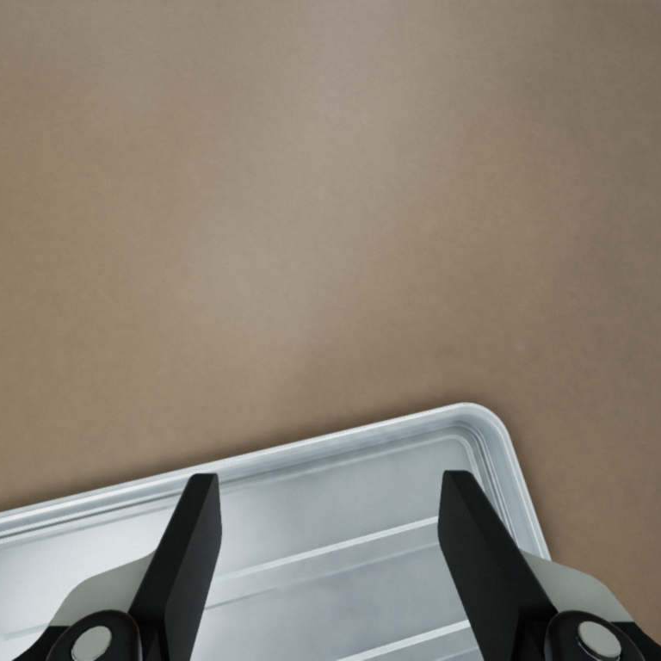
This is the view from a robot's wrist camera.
Would the gripper still be short of pixel [124, 293] after advancing 5.6 cm in the direction it points? Yes
How far forward until the jaws are level with pixel [189, 115]? No need to be exact. Reply in plain English. 16 cm from the fingertips.
from the fingertips, is pixel [360, 9] under 60 cm away Yes
From the hand camera, give pixel [124, 293]'s vertical offset from the gripper centerline. No need to be exact. Reply in plain English. Nudge it 3 cm up.
Move the jaws to point at pixel [189, 115]: how far each way? No need to be exact. Reply in plain English. Move 7 cm left and 12 cm up.
